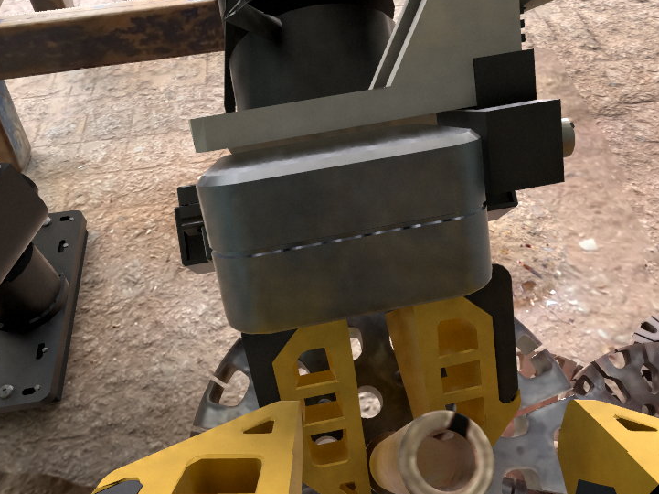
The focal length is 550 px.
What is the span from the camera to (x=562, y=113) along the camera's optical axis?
63.4cm

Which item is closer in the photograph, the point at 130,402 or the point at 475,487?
the point at 475,487

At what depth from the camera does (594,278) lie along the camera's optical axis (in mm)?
498

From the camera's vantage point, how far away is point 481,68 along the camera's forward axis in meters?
0.082

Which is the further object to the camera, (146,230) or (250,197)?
(146,230)

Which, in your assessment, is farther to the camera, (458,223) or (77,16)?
(77,16)

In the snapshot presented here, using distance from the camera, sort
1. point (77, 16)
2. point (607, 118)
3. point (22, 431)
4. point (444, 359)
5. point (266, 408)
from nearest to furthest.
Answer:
point (266, 408), point (444, 359), point (22, 431), point (77, 16), point (607, 118)

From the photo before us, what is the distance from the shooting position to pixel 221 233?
0.247ft

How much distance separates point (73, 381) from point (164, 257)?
138 millimetres

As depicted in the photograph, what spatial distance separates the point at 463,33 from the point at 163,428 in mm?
427

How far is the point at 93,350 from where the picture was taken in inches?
19.05

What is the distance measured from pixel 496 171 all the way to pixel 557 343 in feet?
1.405

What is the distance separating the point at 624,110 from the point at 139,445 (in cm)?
61.7

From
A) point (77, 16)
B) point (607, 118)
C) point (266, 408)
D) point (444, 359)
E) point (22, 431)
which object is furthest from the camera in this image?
point (607, 118)

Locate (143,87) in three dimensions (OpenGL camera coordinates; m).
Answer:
(-0.238, 0.204, -0.706)

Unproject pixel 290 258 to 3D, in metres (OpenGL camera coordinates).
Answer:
(-0.005, -0.002, -0.075)

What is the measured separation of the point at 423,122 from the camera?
0.128m

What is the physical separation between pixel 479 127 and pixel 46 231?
54.4 cm

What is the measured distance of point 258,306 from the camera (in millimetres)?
77

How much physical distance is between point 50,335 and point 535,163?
477 mm

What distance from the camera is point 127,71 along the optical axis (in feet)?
2.388

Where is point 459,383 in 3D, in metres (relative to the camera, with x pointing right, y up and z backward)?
(0.038, -0.040, -0.159)

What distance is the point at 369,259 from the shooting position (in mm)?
77
